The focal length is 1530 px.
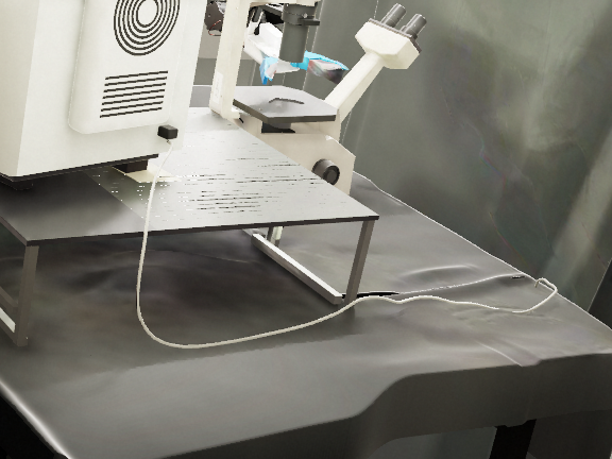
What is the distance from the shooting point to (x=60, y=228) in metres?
2.023

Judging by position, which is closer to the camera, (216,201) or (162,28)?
(162,28)

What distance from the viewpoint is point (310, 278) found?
7.915ft

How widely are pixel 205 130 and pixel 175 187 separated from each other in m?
0.321

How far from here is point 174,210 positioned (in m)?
2.171

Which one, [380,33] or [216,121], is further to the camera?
[380,33]

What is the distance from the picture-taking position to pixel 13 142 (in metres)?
2.032

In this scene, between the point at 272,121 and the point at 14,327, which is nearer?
the point at 14,327

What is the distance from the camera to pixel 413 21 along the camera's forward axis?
2825 millimetres

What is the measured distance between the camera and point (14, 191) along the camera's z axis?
6.949 feet

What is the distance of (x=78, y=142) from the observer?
211.4 centimetres

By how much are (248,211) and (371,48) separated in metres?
0.708

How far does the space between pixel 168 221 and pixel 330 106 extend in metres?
0.714

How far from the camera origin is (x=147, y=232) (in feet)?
6.676

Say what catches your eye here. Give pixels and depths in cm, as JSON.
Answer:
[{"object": "platform", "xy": [266, 183], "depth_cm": 236.8}, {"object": "beige microscope", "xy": [292, 116], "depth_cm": 265.7}]

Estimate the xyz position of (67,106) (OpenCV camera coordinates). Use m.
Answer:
(-0.324, -0.167, 2.072)

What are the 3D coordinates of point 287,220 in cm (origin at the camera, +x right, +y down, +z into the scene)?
(-2.7, -1.3, 222.5)

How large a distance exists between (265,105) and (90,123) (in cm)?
66.8
